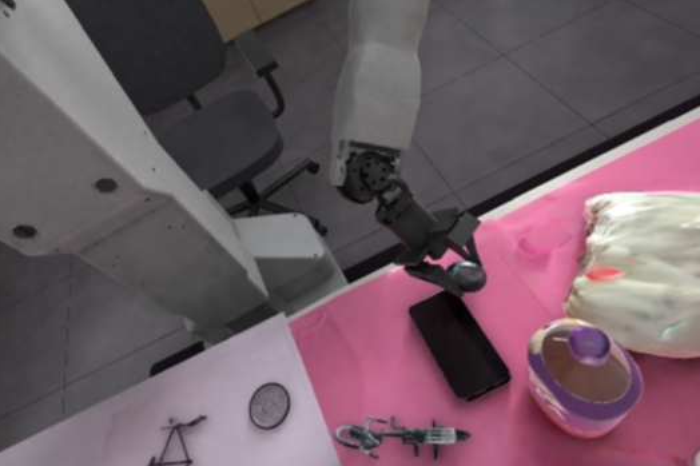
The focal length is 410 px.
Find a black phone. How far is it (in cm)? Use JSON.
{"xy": [446, 311], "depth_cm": 62.2}
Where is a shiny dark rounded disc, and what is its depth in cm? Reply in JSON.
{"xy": [470, 283], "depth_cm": 58.9}
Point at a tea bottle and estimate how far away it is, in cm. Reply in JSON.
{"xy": [575, 399], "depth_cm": 40.6}
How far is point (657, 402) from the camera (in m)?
0.50
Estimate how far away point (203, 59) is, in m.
1.49
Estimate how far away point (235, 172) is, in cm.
136.7
